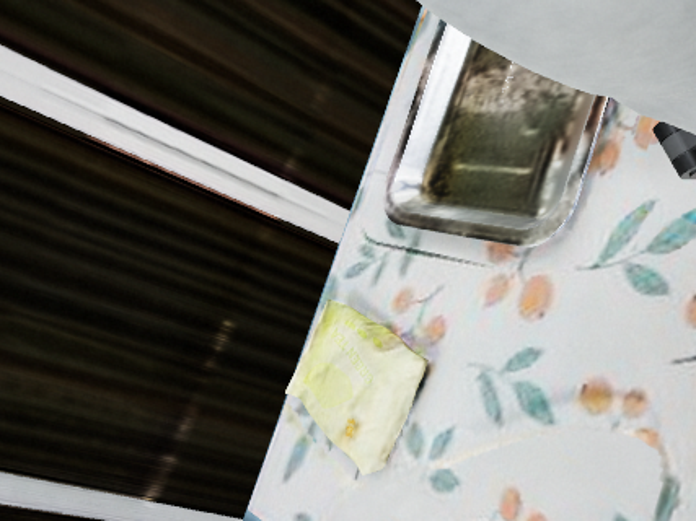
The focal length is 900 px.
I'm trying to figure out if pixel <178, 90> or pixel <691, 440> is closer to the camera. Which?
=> Pixel <691, 440>.
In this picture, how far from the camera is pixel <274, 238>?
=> Around 1170 mm.
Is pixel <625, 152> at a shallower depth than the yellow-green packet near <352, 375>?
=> Yes.
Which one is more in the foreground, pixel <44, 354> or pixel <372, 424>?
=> Pixel <372, 424>.
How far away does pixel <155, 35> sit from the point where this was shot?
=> Around 1008 mm.
